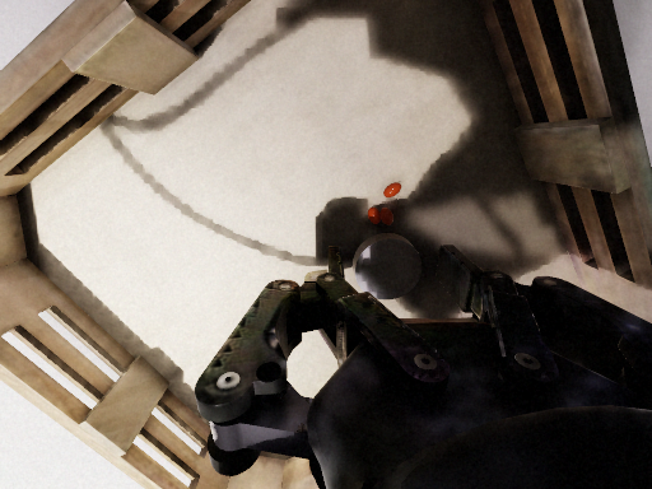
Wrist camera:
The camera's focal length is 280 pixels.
end effector to the spot at pixel (x=415, y=59) axial: 7 mm
lateral correction for the spot at pixel (x=475, y=73): right
sideways and up-down gripper shift to the spot at pixel (x=415, y=59): 7 mm right, then 104 mm up
